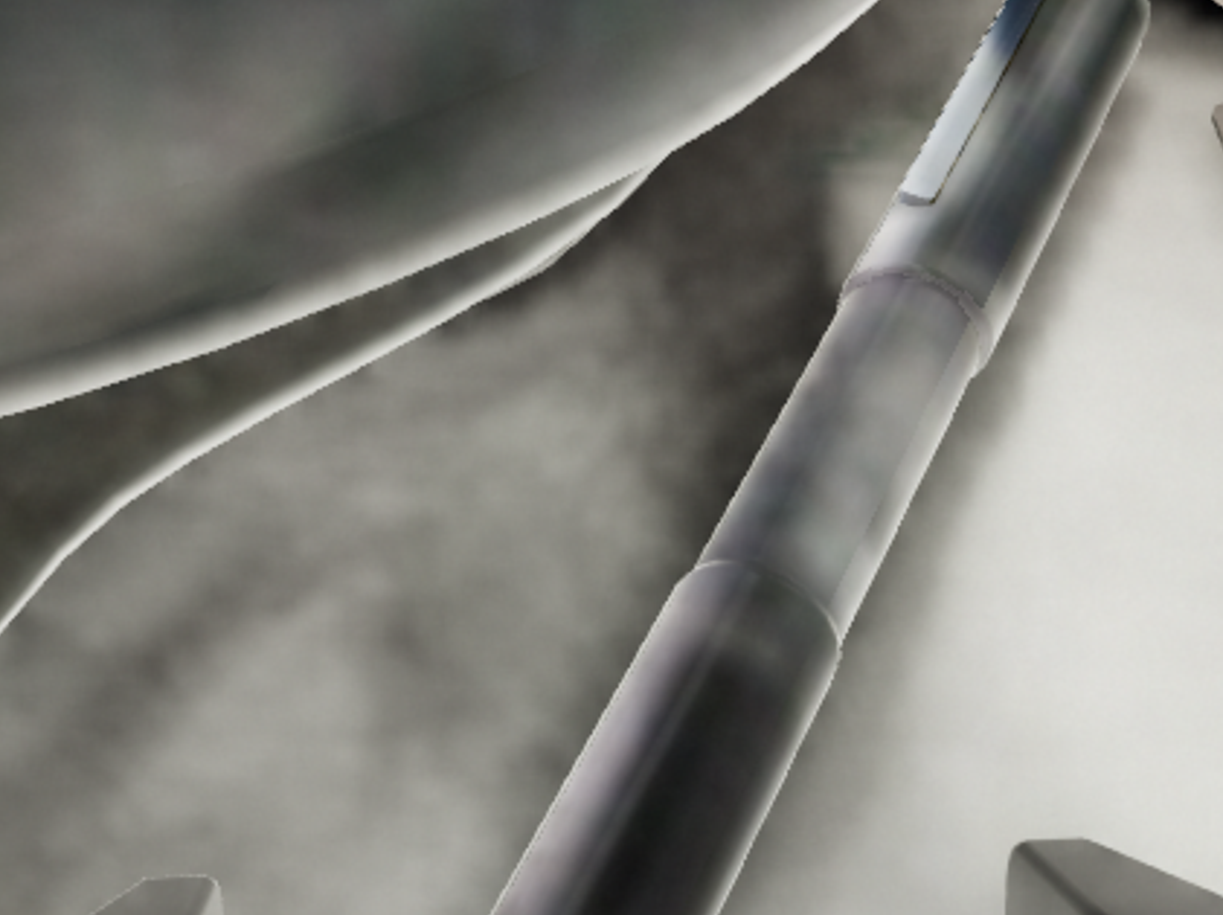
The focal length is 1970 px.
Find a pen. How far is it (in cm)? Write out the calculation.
Location: (858, 454)
Edges: (642, 645), (807, 728)
Size in pixels = sqrt((807 - 642)**2 + (728 - 645)**2) = 185 px
Actual size ~ 1.2 cm
Distance = focal length * actual size / size in pixels = 1970 * 1.2 / 185 = 12.8 cm
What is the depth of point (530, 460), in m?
0.16
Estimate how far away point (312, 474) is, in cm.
15.6
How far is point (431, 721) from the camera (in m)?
0.14
